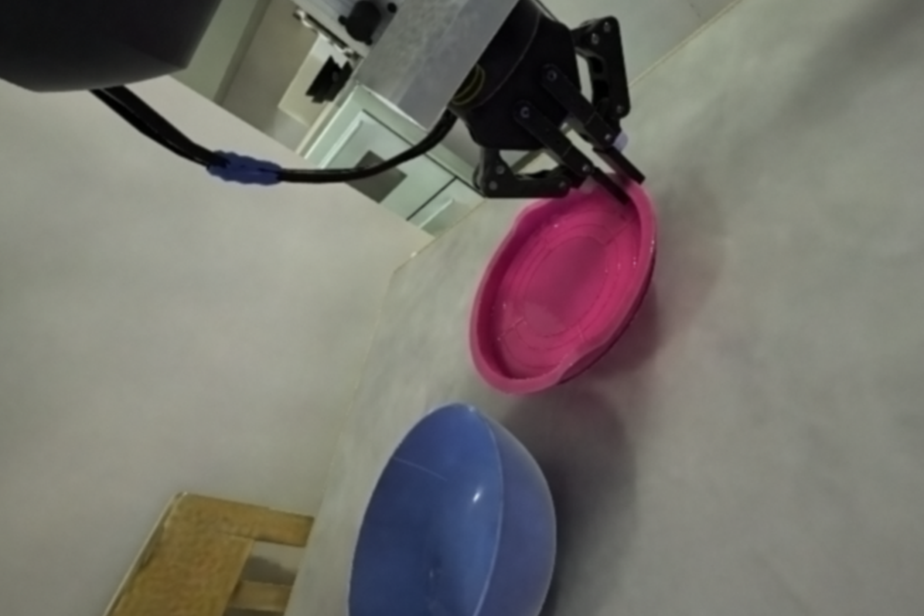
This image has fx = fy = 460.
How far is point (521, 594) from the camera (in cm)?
22.8
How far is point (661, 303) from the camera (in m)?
0.314
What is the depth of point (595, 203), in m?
0.363
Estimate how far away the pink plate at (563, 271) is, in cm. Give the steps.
True size ~ 17.0 cm
Opposite edges: (500, 390), (629, 178)
Size in the image = sqrt((629 - 500)**2 + (390 - 178)**2) = 248 px
Distance from the camera = focal length * true size / size in the image = 460 * 17.0 / 248 = 31.5 cm
